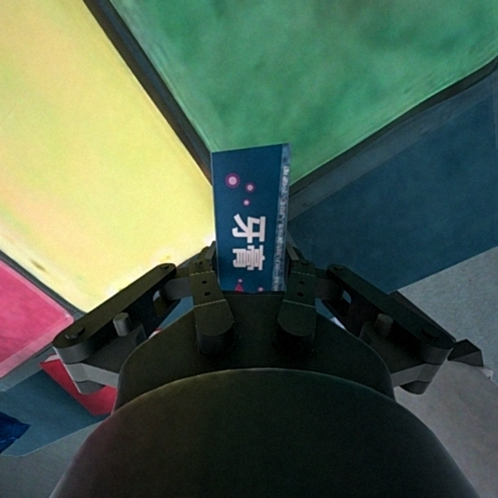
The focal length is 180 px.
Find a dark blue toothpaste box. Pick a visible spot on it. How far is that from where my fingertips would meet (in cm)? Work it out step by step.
Where the fingertips would meet: at (250, 253), depth ~ 15.4 cm
Dark blue toothpaste box: at (241, 257), depth ~ 12.9 cm
Ahead = object depth - fingertip depth = 12.9 - 15.4 = -2.5 cm
Right of the fingertips ~ -0.6 cm
Down from the fingertips ~ 0.3 cm
Distance = sqrt(ahead**2 + right**2 + down**2) = sqrt((-2.5)**2 + (-0.6)**2 + 0.3**2) = 2.6 cm
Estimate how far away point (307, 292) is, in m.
0.077
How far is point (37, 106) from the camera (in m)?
0.175
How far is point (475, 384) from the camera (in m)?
0.269
